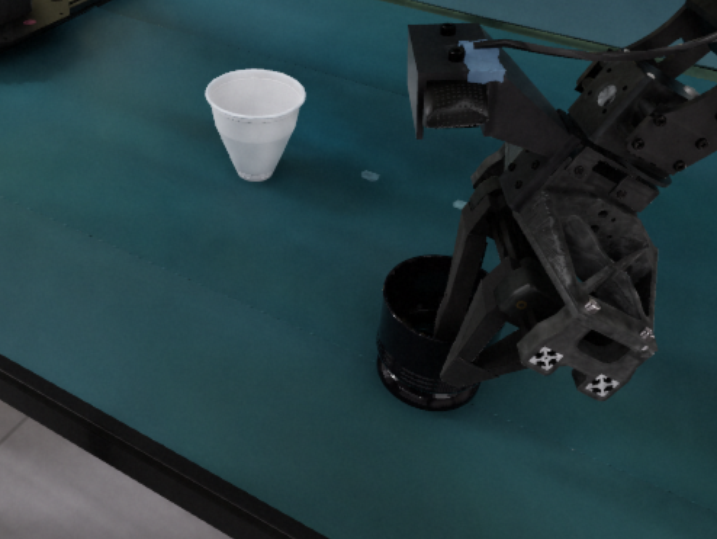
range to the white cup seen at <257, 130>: 55.0 cm.
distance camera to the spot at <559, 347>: 30.7 cm.
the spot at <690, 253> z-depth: 59.1 cm.
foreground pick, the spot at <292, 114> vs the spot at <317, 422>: The spot at <317, 422>.
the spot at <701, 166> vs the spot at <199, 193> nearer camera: The spot at <199, 193>.
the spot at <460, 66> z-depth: 28.4 cm.
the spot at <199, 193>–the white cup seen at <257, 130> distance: 8.1 cm.
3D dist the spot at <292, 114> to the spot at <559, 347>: 32.4 cm.
